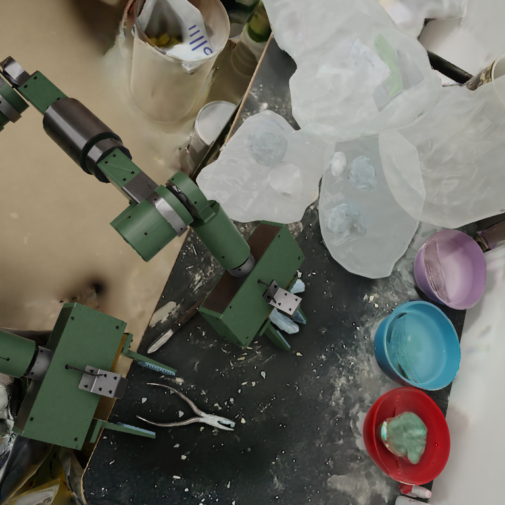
Input: In the real world, how wide is the purple bowl at (457, 275)? Roughly is fine. Tell me briefly.
Output: Best guess: 4 inches.
Input: Compare the depth of the red bowl at (405, 475) and the purple bowl at (457, 275); which is closer to the camera? Answer in a sentence.
Output: That would be the red bowl.
Input: Please tell me the depth of the tall white bucket as seen from the camera. Roughly is fine. Tell me briefly.
Output: Somewhere near 63 inches.
